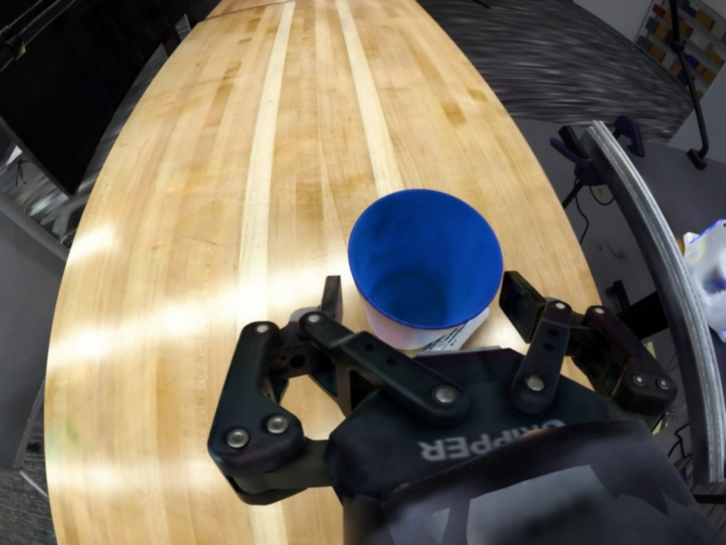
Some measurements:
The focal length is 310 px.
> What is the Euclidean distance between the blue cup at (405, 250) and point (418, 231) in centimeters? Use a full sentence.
The vector from the blue cup at (405, 250) to point (418, 231) has a length of 2.3 cm.
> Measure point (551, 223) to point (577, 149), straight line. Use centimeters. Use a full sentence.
Measured point to point, point (551, 223) and point (577, 149) are 40.0 cm apart.
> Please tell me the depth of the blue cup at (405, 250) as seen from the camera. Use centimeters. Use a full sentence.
In camera coordinates, the blue cup at (405, 250) has a depth of 22.4 cm.
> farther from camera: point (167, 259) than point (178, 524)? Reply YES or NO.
YES.
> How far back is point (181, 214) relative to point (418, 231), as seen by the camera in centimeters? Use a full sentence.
The depth of point (181, 214) exceeds that of point (418, 231) by 8.3 cm.
